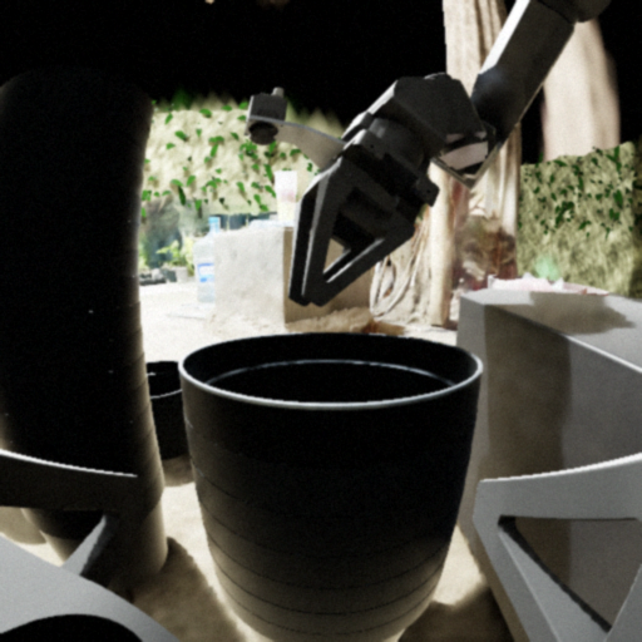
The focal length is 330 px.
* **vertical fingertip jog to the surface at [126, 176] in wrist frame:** Up: 15.7 cm
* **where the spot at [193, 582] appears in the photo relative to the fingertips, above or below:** Below
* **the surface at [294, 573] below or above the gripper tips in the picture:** Below
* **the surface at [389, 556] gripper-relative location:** Right: 2.9 cm, down: 3.0 cm, forward: 2.0 cm
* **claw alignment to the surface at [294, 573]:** Left: 0.6 cm, down: 3.8 cm
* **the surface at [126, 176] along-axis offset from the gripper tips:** 7.9 cm
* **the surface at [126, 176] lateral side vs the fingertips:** Left
